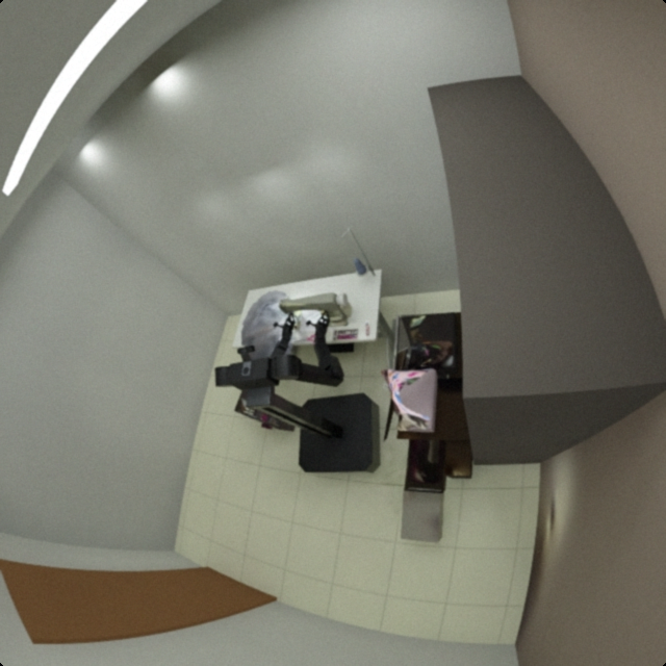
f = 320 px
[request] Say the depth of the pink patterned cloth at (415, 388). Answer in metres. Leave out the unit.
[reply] 1.72
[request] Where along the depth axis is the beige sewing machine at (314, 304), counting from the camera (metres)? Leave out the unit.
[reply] 2.08
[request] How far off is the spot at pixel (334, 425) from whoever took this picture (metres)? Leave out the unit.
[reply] 2.26
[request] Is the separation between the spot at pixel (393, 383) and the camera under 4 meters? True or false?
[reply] True
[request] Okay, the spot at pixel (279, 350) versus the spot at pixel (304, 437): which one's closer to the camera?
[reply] spot at pixel (279, 350)
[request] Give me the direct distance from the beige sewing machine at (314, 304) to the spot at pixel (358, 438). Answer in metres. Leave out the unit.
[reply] 1.03
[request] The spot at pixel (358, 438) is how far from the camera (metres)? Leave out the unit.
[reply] 2.29
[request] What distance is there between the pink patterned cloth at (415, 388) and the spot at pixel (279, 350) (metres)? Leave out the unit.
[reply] 0.90
